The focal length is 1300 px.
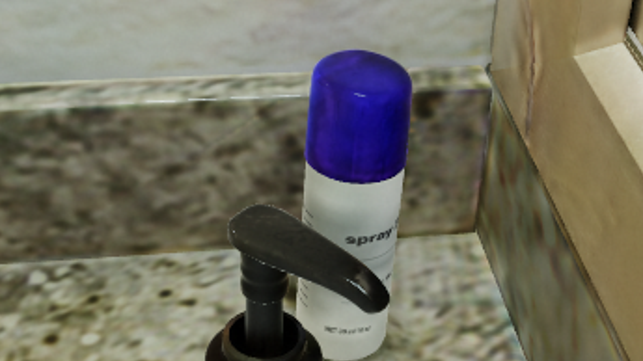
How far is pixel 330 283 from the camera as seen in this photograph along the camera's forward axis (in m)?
0.260

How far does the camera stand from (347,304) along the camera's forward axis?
487 millimetres

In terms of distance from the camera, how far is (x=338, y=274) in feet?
0.852

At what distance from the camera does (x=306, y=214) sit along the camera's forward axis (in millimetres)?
478

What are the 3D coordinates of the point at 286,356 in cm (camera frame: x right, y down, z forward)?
(-0.8, 3.8, 28.5)

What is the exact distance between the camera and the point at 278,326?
28.6cm

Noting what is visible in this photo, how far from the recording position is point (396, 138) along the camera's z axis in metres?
0.453

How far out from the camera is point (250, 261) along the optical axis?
272 mm

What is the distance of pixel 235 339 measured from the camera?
0.296m

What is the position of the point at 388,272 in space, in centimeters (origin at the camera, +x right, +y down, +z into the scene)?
(2.5, 3.5, 49.0)

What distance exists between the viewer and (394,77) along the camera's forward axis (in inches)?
17.79

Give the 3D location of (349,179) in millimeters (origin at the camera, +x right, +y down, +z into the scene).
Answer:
(10, 0, 456)
